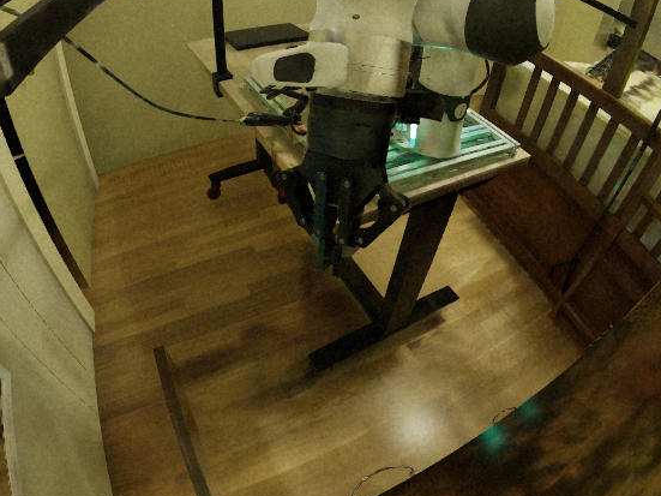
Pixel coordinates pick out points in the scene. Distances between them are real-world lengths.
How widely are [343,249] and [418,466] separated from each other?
104.5 cm

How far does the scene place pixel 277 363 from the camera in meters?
1.334

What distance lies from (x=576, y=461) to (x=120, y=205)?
2115 millimetres

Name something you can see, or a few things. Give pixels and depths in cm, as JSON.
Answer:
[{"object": "laptop", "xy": [245, 40], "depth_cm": 132.0}]

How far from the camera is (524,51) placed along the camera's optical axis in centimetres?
26.2

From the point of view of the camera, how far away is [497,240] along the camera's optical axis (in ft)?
5.929

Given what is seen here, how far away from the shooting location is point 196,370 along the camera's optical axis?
1.290 meters

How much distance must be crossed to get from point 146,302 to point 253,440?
72.6 centimetres

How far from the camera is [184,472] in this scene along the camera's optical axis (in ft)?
3.407

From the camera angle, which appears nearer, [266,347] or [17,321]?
[17,321]

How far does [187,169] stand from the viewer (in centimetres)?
206.4

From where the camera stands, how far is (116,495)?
37.34 inches

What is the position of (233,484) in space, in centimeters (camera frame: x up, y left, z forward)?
(-73.7, 31.1, 103.0)

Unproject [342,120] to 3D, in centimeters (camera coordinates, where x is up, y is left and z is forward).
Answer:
(10.0, -0.9, 29.5)

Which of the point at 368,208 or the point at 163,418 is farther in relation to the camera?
the point at 163,418

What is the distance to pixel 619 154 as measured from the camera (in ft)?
3.621

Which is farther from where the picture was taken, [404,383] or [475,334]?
[475,334]

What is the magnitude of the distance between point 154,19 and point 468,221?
75.70 inches
